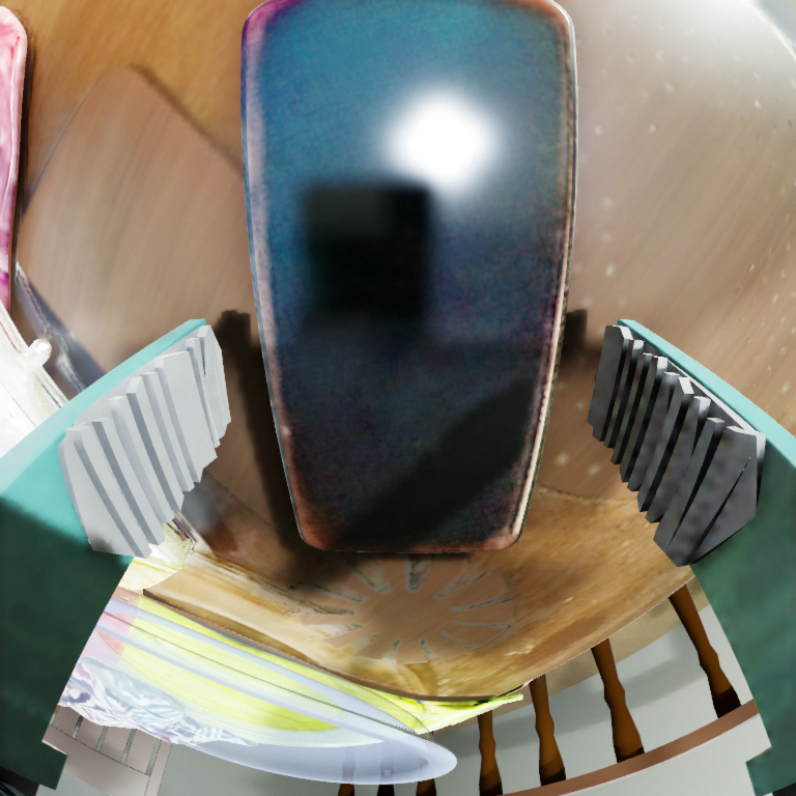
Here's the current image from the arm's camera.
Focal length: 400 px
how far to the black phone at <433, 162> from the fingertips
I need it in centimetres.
4.4 centimetres
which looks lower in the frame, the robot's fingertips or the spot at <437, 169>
The robot's fingertips
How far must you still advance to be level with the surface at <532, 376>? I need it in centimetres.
1.3 centimetres
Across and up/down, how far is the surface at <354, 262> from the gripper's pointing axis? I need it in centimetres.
Left 1.2 centimetres, up 1.9 centimetres
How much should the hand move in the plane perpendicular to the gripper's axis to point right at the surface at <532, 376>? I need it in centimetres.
Right 3.0 centimetres, down 0.7 centimetres
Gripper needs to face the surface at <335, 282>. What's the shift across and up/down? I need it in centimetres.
Left 1.7 centimetres, up 1.5 centimetres
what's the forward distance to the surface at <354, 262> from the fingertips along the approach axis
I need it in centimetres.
1.4 centimetres
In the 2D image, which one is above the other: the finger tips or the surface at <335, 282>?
The surface at <335, 282>
